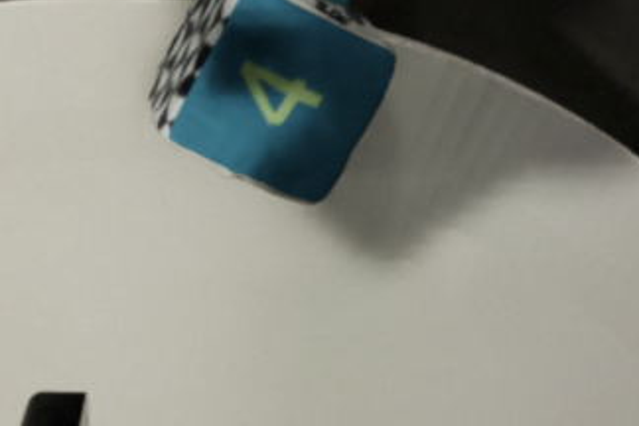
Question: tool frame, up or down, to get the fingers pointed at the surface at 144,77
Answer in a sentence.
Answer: In the gripper's frame, pointing straight at the surface at 144,77 requires the gripper to move down.

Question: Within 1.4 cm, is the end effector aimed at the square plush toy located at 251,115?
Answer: Nope.

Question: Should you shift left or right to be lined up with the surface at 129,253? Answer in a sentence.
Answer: The answer is left.

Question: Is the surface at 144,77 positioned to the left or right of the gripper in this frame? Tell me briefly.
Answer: Left for the surface at 144,77.

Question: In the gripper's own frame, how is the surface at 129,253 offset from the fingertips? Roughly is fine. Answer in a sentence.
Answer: The fingertips will meet the surface at 129,253 after a gripper-frame move of 6 cm to the left, 12 cm down and 43 cm forward.

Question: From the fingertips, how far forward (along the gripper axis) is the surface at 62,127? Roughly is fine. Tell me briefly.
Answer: 42 cm ahead.

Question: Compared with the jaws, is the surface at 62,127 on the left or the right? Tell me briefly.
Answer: The surface at 62,127? left.

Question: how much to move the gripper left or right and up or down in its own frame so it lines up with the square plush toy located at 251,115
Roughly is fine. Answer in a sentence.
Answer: Move the gripper 1 cm to the left and 3 cm down.

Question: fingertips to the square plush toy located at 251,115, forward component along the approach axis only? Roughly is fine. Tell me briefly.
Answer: 35 cm in the pointing direction.

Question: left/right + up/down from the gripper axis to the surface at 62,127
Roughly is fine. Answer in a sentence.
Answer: Aligning the claw with the surface at 62,127 in the gripper's own frame takes 9 cm to the left and 5 cm down.

